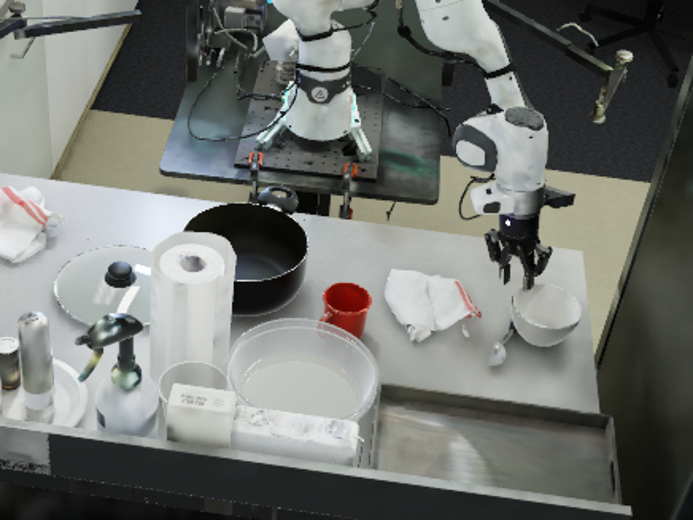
Find the distance between the point at [477, 379] and the camera. In m, please. 2.21
Tell me the distance from the viewpoint to the white bowl @ [539, 314]. In m, please. 2.34
Work out whether the red striped white towel @ [449, 302] or the spray bottle @ [123, 388] is the more distant one. red striped white towel
Give the 3D distance separating the white paper towel roll @ [197, 294] and the red striped white towel @ [449, 302]. In m, please. 0.60
What distance is there between the white bowl @ [539, 314] and the spray bottle @ [123, 388], in m? 0.87
Does the white paper towel roll @ [197, 294] fall at a range of less than 1.1 metres from the camera? Answer yes or no. no
Tell me how far into the scene the point at [544, 194] sits, measured from the camera. In m, please. 2.19
